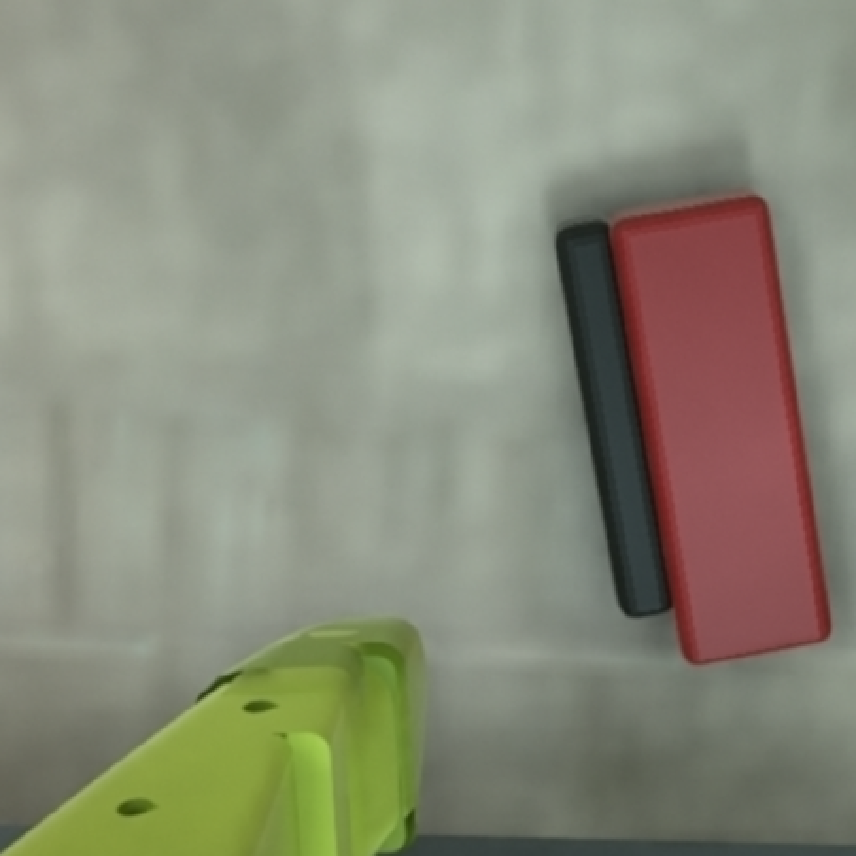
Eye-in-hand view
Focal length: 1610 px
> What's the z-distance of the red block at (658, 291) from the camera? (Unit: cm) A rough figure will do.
Maybe 11 cm.
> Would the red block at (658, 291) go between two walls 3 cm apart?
yep
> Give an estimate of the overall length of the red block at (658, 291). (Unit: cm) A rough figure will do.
3 cm end to end.
